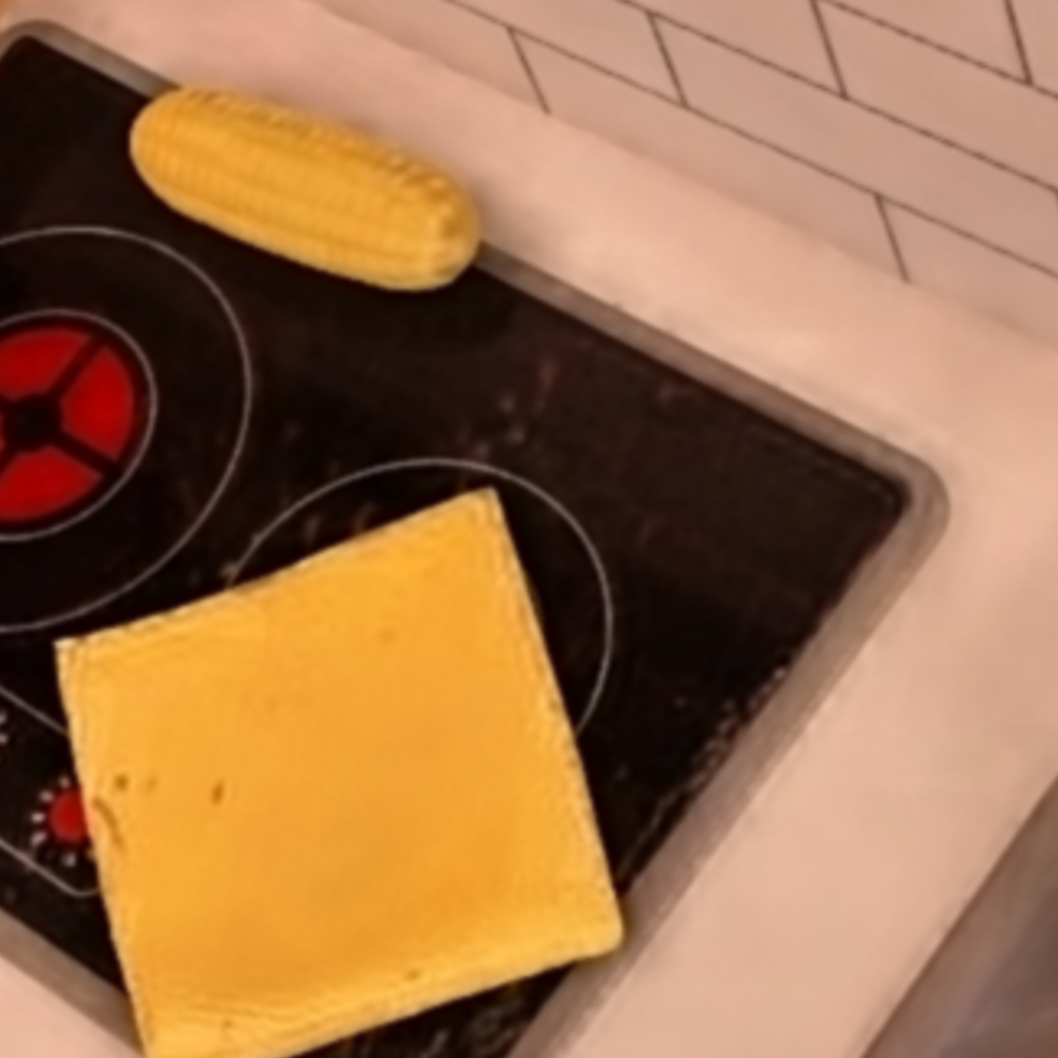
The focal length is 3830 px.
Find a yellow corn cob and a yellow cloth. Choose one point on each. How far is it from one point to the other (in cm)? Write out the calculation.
Yellow corn cob: at (294, 187), depth ≈ 86.2 cm
Yellow cloth: at (340, 815), depth ≈ 80.5 cm
Gap across the image ≈ 13.4 cm
Depth gap = 86.2 - 80.5 = 5.7 cm
Total distance = √(gap across the image² + depth gap²) = √(13.4² + 5.7²) = 14.6 cm
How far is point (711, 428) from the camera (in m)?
0.828
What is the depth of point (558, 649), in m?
0.813
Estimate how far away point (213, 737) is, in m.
0.825
